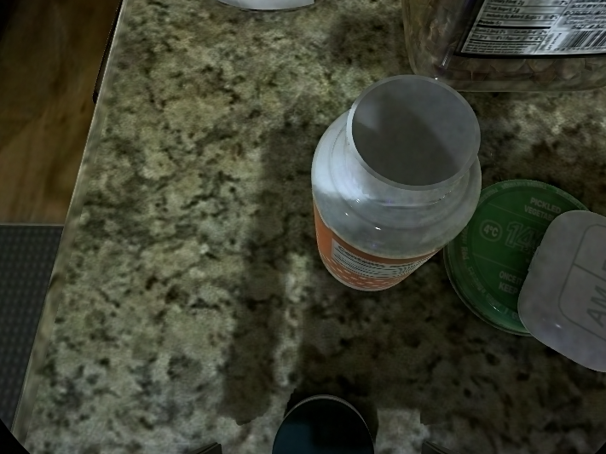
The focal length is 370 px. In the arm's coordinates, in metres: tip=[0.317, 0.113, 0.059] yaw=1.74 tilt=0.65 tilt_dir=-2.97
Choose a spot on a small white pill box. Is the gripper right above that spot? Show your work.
Small white pill box: at (573, 291)
Spot straight below the gripper: (322, 450)
Offset right in the picture ≈ 0.094 m
Offset up in the picture ≈ 0.057 m
Picture right, in the arm's axes = (cos(yaw), sin(yaw)) = (cos(1.74), sin(1.74)) = (-0.168, 0.986)
Picture up, in the arm's axes = (-sin(yaw), cos(yaw)) = (-0.986, -0.168)
Move = offset right × picture right + offset up × picture up = 0.094 × (-0.168, 0.986) + 0.057 × (-0.986, -0.168) = (-0.072, 0.083) m
New position = tip + move = (0.317, 0.113) + (-0.072, 0.083) = (0.245, 0.196) m
Length of the move = √((-0.072)² + 0.083²) = 0.110 m
Lined up (within 0.02 m)? 0.110 ≥ 0.02, so no
